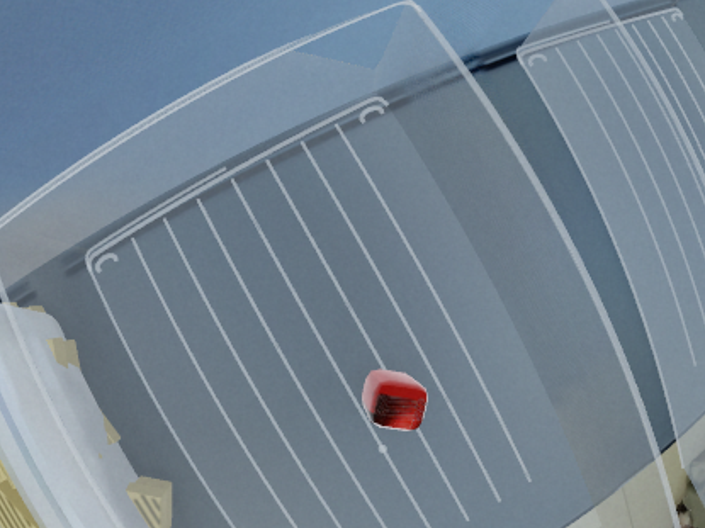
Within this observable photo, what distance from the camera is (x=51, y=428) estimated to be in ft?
0.48

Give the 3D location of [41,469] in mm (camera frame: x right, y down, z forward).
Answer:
(-95, 64, 109)

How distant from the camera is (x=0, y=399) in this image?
0.10 m

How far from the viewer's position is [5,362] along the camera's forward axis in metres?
0.14

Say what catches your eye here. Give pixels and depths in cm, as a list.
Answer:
- empty clear bin (687, 177): 16.2 cm
- red block (403, 404): 18.2 cm

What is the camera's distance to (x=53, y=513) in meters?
0.10

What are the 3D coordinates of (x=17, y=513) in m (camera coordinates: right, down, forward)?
(-0.166, 0.126, 0.164)

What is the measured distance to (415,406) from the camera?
7.18 inches

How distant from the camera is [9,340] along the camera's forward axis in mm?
147

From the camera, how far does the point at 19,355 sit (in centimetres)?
15.0

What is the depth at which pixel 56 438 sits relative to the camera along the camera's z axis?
14.7cm
